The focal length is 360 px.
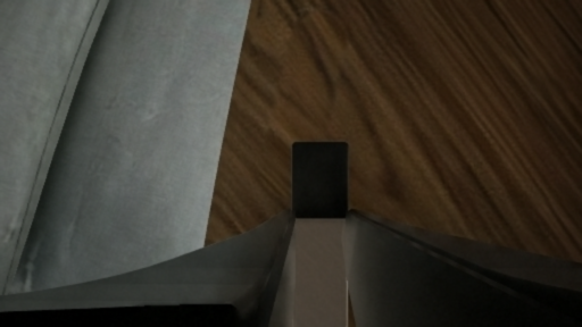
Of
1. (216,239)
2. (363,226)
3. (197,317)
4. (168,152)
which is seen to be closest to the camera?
(197,317)

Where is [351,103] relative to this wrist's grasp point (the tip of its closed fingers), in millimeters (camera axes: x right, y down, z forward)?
(22, -44, 75)

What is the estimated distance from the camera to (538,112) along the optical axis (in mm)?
169

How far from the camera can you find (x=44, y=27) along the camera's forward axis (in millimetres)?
425

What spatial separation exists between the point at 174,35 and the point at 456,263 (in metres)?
0.534

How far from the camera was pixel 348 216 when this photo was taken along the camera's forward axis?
0.283ft

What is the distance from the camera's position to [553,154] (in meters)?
0.168

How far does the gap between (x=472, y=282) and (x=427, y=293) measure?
0.010m

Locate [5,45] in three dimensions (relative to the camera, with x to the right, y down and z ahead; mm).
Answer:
(-319, -131, 400)

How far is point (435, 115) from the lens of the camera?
169mm

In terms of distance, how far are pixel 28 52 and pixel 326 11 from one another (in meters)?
0.406

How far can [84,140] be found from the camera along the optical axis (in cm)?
49.5

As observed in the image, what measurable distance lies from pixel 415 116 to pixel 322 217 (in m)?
0.100

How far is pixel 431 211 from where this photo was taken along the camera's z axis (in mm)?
167

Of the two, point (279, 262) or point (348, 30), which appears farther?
point (348, 30)

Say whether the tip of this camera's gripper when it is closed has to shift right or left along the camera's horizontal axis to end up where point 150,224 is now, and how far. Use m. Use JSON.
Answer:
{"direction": "left", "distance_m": 0.193}

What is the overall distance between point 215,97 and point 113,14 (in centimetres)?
20.7

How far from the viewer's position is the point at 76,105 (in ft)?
1.670

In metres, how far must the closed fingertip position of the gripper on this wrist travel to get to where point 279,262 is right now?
0.060

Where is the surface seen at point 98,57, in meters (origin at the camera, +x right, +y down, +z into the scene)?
(-0.277, -0.153, 0.515)

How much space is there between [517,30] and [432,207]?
0.094m

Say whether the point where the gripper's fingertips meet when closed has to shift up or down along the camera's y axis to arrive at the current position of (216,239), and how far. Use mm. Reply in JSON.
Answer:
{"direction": "down", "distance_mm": 20}

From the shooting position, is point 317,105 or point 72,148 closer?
point 317,105

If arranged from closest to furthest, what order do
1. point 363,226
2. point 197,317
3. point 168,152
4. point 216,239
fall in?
point 197,317
point 363,226
point 216,239
point 168,152

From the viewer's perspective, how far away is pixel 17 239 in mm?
426

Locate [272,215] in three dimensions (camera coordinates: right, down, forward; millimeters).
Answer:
(-9, 24, 167)

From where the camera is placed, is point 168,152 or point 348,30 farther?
point 168,152
